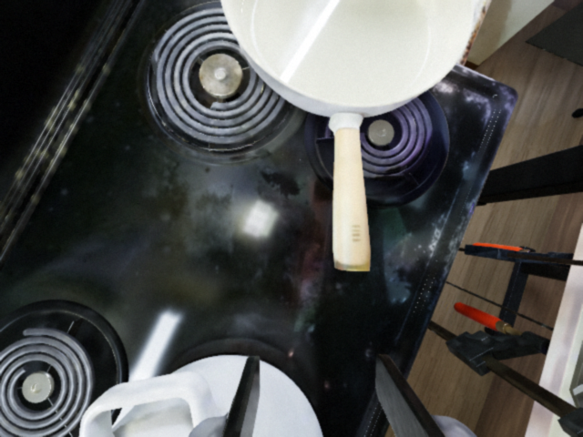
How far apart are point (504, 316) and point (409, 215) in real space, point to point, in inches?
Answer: 58.8
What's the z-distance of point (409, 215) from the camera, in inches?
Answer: 9.4
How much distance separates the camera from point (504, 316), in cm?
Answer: 104.4
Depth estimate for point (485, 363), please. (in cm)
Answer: 25.4
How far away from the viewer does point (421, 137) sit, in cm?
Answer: 23.1
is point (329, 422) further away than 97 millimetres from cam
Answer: yes
